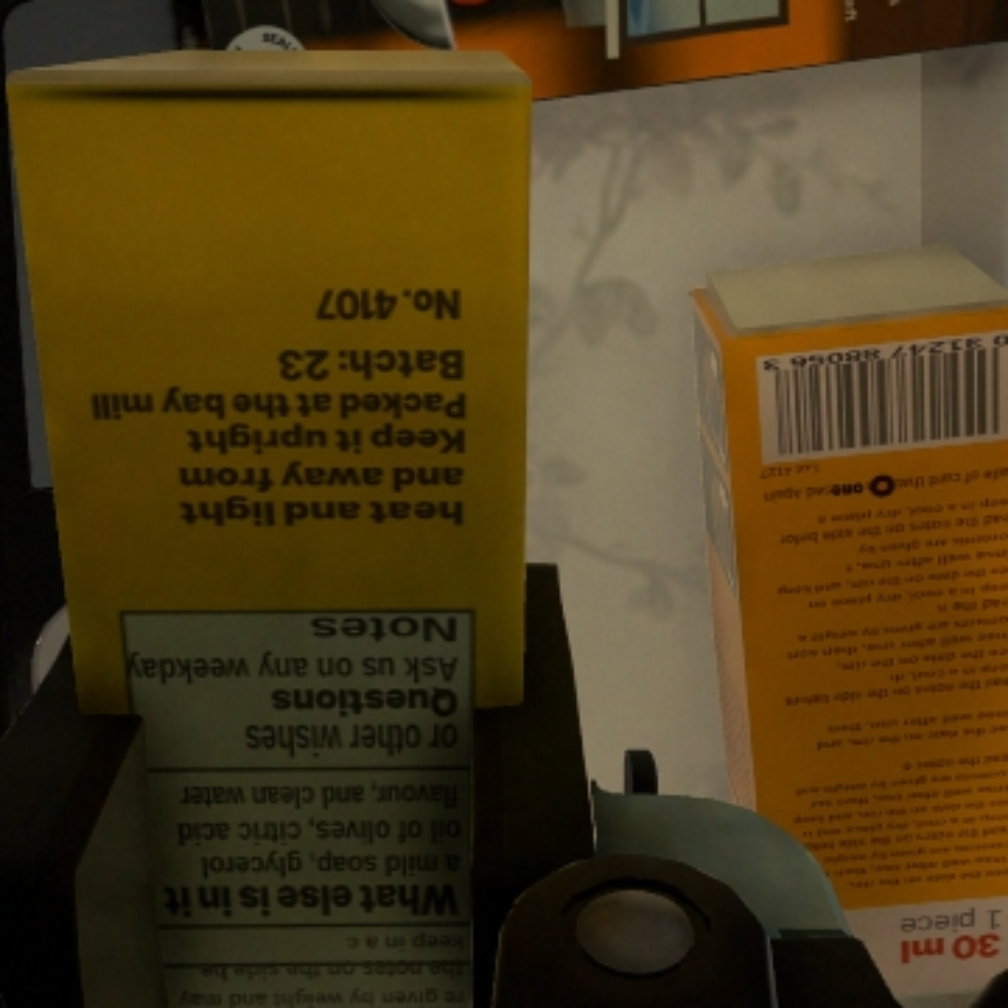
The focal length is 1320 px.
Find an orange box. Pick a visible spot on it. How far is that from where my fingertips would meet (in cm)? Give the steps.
Where the fingertips would meet: at (345, 687), depth ≈ 10.1 cm
Orange box: at (855, 595), depth ≈ 22.3 cm
Forward = object depth - fingertip depth = 22.3 - 10.1 = 12.2 cm
Right of the fingertips ≈ 7.3 cm
Down from the fingertips ≈ 0.1 cm
Straight-line distance = sqrt(forward^2 + right^2 + down^2) = sqrt(12.2^2 + 7.3^2 + 0.1^2) = 14.2 cm
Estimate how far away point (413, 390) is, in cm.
7.0
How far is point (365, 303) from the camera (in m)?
0.07
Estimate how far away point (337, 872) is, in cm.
8.1
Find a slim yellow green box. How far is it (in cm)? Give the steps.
Pixel: (256, 469)
Edges: (59, 529), (526, 529)
Size in the image = 526 - 59 = 467 px
True size ≈ 2.6 cm
Distance from the camera = focal length * true size / size in the image = 1320 * 2.6 / 467 = 7.3 cm
